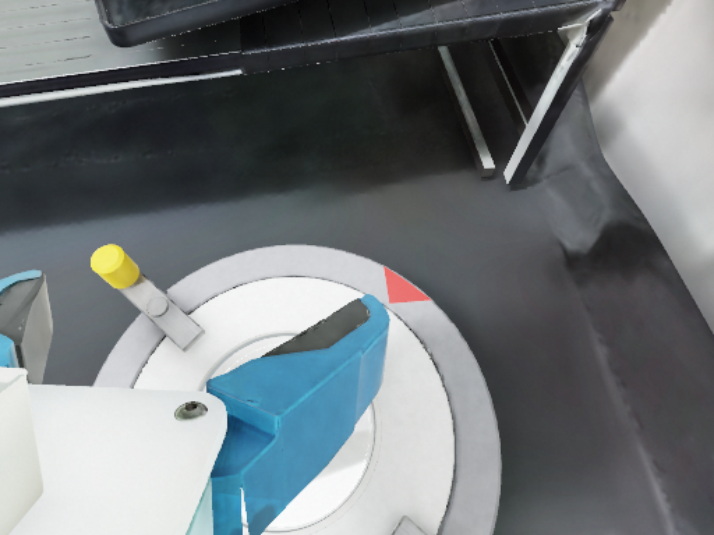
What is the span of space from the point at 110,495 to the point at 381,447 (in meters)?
0.16

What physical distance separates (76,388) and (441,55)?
16.95 inches

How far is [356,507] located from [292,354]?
0.387ft

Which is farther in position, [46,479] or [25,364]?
[25,364]

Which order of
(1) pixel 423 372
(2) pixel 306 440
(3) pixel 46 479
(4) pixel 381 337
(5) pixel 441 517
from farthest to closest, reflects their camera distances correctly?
(1) pixel 423 372 > (5) pixel 441 517 > (4) pixel 381 337 > (2) pixel 306 440 > (3) pixel 46 479

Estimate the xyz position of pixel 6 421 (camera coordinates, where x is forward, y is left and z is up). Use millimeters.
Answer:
(60, 52, -23)

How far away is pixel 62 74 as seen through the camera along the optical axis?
200 mm

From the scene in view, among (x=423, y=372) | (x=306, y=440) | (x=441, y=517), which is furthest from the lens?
(x=423, y=372)

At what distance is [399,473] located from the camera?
210mm

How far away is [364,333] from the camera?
5.63 inches

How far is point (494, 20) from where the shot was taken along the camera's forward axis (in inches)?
8.83

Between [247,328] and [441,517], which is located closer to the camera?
[441,517]

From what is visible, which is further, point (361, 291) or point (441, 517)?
point (361, 291)

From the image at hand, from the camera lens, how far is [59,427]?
8.9 cm

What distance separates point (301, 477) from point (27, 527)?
6.0cm

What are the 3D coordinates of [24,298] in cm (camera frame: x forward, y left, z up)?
(14.9, 12.2, -1.2)

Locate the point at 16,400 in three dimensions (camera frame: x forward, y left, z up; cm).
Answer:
(6.2, 5.2, -2.0)

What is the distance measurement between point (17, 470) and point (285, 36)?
0.21 meters

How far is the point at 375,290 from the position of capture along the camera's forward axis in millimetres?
253

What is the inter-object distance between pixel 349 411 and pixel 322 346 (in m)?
0.02

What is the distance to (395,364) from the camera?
233 millimetres

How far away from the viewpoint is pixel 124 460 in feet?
0.27

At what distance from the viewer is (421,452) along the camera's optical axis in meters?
0.21
